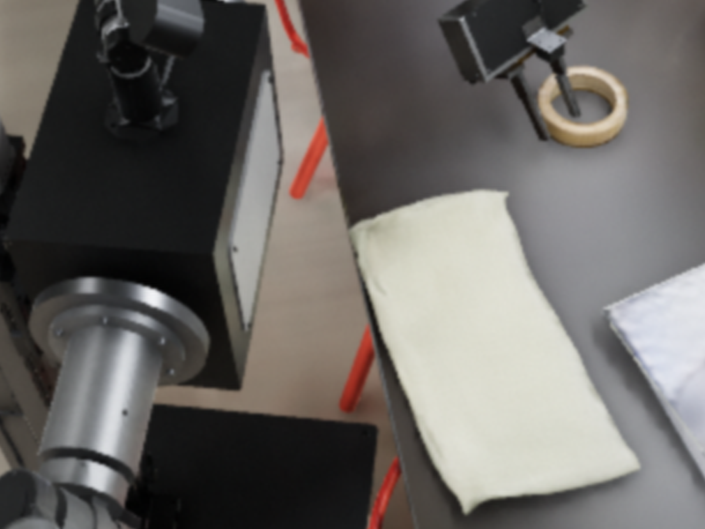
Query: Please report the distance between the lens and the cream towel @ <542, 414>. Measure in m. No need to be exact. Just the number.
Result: 1.4
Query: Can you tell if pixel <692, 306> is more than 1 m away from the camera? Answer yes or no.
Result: yes
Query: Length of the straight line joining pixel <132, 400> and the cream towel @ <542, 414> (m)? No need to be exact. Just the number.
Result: 0.5
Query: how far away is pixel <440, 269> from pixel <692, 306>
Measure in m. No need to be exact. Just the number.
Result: 0.3
